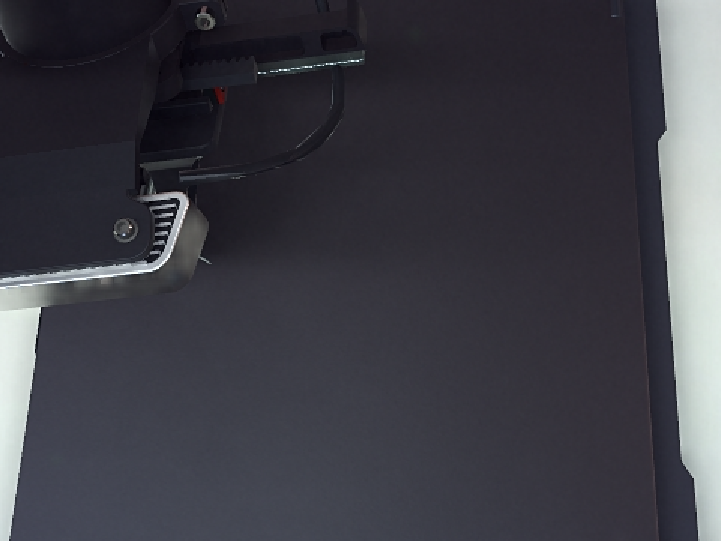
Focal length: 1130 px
Where along the depth axis is the spot at column 487, row 57, counting from the camera?
[1] 19.8in [2] 10.0in
=> 1
If I drew a straight line from the spot at column 227, row 355 to the spot at column 670, row 534, how long would it be?
[1] 10.7in [2] 7.4in
=> 2
Estimate how far the spot at column 430, row 84 lies from the spot at column 487, row 57 in the physical scene.
[1] 2.4in [2] 4.8in [3] 1.2in
=> 3
depth from camera for the spot at column 227, row 355
[1] 17.4in [2] 34.0in
=> 1
Is the gap between the camera and the spot at column 609, row 331 smaller than 8in?
[1] No [2] Yes
=> 1
i need the depth for the spot at column 227, row 224
[1] 10.9in [2] 6.5in [3] 18.2in [4] 30.3in
=> 3
